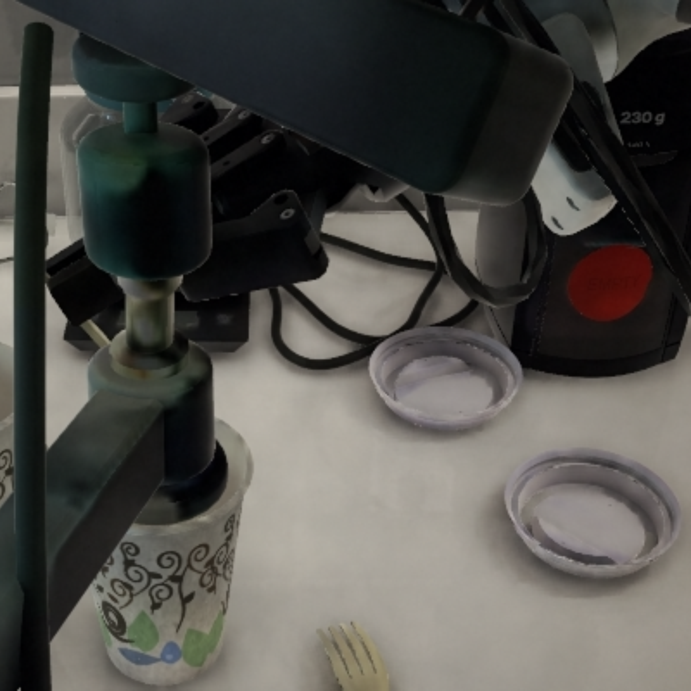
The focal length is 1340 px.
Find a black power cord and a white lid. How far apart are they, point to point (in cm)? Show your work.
Black power cord: at (372, 341), depth ≈ 87.0 cm
White lid: at (589, 496), depth ≈ 75.0 cm
Offset across the image ≈ 13.7 cm
Depth offset = 87.0 − 75.0 = 12.0 cm
Distance = √(offset across the image² + depth offset²) = √(13.7² + 12.0²) = 18.2 cm
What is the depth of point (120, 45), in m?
0.284
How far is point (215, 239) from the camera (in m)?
0.487
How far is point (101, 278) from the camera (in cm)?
52.2
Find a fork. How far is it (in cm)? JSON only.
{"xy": [361, 683], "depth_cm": 63.1}
